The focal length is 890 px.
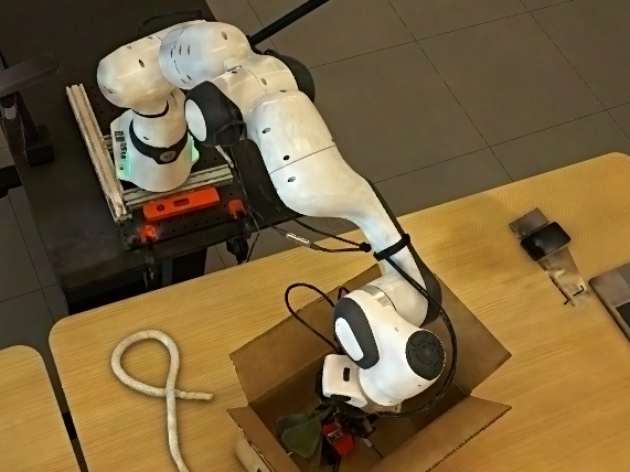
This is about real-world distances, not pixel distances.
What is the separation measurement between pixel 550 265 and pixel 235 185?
74.4cm

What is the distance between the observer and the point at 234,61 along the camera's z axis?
4.603 ft

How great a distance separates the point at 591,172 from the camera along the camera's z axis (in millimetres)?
2237

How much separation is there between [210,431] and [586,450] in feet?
2.511

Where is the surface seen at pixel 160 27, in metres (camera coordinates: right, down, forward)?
(-0.389, -0.527, 2.221)

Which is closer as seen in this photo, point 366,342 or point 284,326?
point 366,342

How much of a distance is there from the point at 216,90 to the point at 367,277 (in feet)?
1.495

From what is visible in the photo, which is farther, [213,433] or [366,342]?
[213,433]

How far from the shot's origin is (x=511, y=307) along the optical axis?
1.992 meters

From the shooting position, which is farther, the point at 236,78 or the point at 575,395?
the point at 575,395

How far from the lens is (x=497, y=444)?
181.6 cm

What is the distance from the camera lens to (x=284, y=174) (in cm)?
130.2

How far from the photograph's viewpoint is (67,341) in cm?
177.6

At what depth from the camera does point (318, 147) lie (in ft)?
4.253

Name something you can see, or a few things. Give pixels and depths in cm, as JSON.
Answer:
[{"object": "white rope", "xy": [170, 344], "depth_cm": 179.3}, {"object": "spirit level", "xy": [180, 204], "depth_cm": 192.6}]

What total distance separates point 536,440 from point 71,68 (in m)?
1.344

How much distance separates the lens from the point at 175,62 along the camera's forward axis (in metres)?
1.467

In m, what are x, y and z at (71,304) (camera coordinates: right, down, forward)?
(-0.751, 0.213, 2.723)
